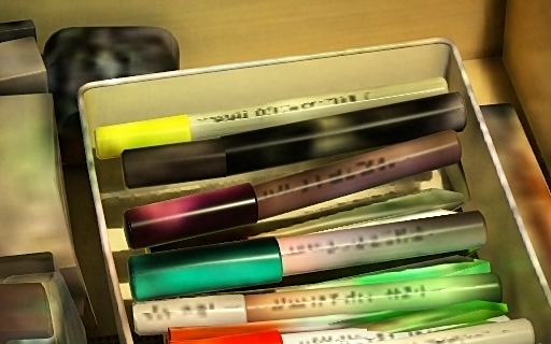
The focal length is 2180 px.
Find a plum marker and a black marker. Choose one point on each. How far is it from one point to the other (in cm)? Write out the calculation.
Plum marker: pixel (310, 184), depth ~ 82.9 cm
Black marker: pixel (206, 161), depth ~ 83.8 cm
Offset across the image ~ 4.1 cm
Depth offset = 83.8 - 82.9 = 0.9 cm
Distance = sqrt(offset across the image**2 + depth offset**2) = sqrt(4.1**2 + 0.9**2) = 4.2 cm
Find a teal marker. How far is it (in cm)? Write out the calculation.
Location: (224, 259)
Opposite edges: (128, 279), (487, 230)
Apparent span = sqrt((487 - 128)**2 + (279 - 230)**2) = 362 px
Physical span ~ 13.4 cm
Distance = focal length * physical span / apparent span = 2180 * 13.4 / 362 = 80.7 cm
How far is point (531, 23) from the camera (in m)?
0.907
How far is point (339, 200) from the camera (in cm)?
89.2
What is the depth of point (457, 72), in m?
0.874
